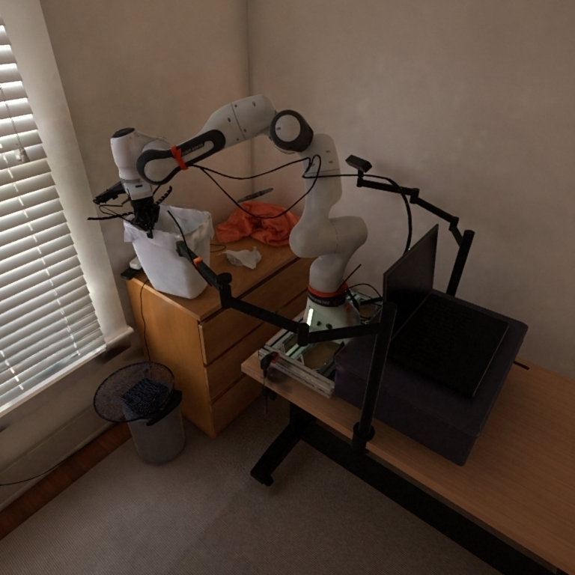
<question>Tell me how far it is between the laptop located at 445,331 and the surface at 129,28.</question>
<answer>approximately 144 centimeters</answer>
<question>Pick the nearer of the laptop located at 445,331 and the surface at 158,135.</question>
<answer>the laptop located at 445,331</answer>
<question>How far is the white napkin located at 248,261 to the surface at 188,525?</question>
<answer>approximately 108 centimeters</answer>
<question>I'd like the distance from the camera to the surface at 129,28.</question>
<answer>approximately 142 centimeters</answer>
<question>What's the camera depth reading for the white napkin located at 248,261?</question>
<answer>approximately 178 centimeters</answer>
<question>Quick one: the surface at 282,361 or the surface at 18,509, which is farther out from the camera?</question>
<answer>the surface at 18,509</answer>
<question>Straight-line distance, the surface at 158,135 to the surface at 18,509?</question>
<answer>approximately 161 centimeters</answer>
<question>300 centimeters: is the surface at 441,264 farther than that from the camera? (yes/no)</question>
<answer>no</answer>
